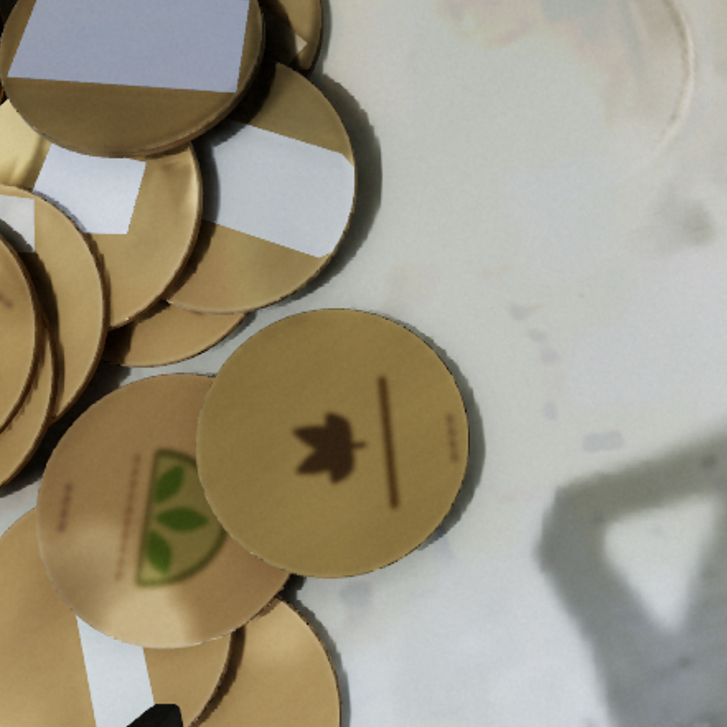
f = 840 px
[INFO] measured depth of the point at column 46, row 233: 180 mm
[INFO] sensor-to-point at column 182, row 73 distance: 178 mm
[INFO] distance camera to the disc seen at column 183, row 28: 182 mm
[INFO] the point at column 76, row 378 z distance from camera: 175 mm
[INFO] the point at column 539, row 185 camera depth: 180 mm
